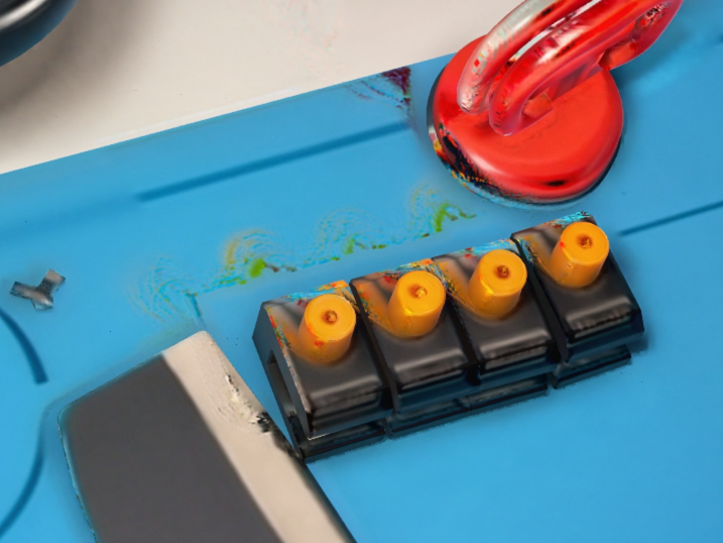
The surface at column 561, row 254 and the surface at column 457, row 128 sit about two inches from each other.
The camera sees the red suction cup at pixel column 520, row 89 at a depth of twenty-two inches.
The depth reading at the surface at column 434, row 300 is twenty-two inches.
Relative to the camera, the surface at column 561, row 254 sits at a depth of twenty-three inches.
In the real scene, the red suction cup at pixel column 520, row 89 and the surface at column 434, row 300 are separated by two inches, point to point.
